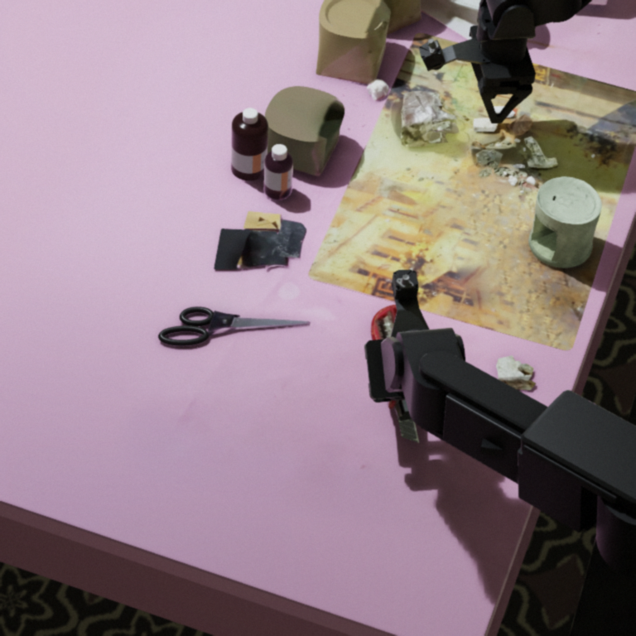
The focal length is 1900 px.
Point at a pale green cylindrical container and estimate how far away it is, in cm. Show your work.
Position in the image: (562, 212)
Opposite edges: (554, 266), (574, 178)
Size in the image = sqrt((574 - 554)**2 + (266 - 178)**2) = 90 px
True size ~ 11.1 cm
Distance from the camera = focal length * true size / size in the image = 1900 * 11.1 / 90 = 234.3 cm
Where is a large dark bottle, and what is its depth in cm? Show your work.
Position in the image: (250, 122)
Opposite edges: (231, 144), (267, 144)
Size in the image = 267 - 231 = 36 px
True size ~ 4.6 cm
Distance from the camera = focal length * true size / size in the image = 1900 * 4.6 / 36 = 242.8 cm
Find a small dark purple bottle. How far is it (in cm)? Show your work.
Position in the image: (277, 177)
Opposite edges: (264, 175), (292, 175)
Size in the image = 292 - 264 = 28 px
True size ~ 3.5 cm
Distance from the camera = focal length * true size / size in the image = 1900 * 3.5 / 28 = 237.5 cm
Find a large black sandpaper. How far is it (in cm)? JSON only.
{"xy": [252, 250], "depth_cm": 234.1}
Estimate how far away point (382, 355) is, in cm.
207.1
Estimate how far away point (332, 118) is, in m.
2.415
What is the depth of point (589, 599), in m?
2.621
